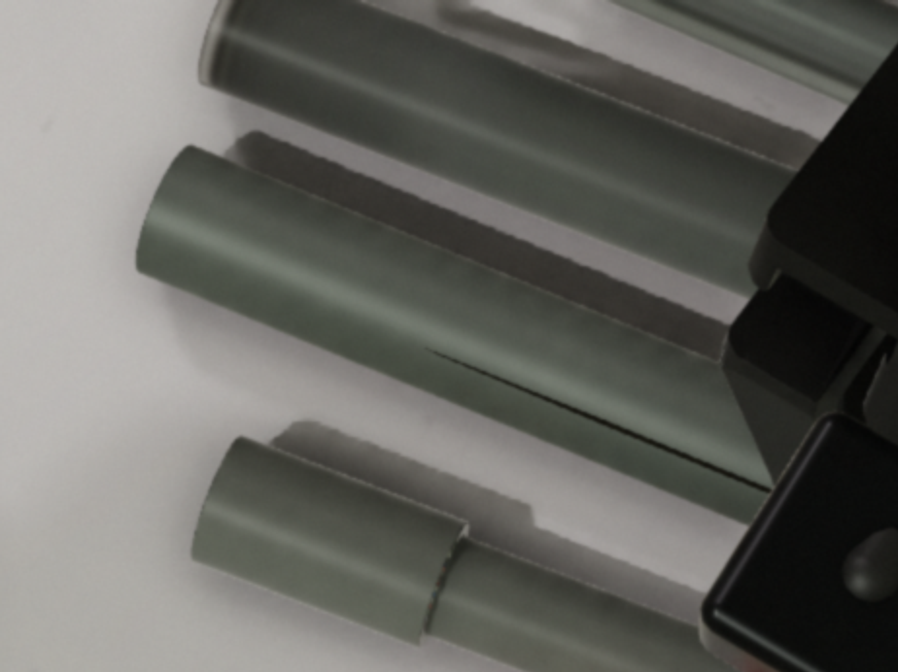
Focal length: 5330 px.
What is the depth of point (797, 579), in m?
0.846
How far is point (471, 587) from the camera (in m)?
1.031
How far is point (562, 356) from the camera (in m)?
1.036
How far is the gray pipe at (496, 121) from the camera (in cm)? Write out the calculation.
Actual size ≈ 2.7 cm
Edges: (470, 190), (519, 62)
Size in the image = √((519 - 470)² + (190 - 62)²) = 137 px
Distance = focal length · actual size / size in the image = 5330 · 2.7 / 137 = 105.0 cm
